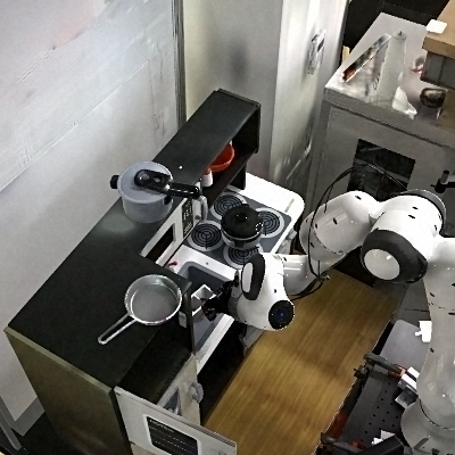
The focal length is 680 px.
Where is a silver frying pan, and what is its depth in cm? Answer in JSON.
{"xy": [165, 299], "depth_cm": 148.9}
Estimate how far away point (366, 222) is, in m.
1.307
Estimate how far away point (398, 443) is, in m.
1.280
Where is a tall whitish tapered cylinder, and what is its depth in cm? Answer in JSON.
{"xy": [391, 77], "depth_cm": 204.8}
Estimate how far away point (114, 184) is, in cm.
160.3
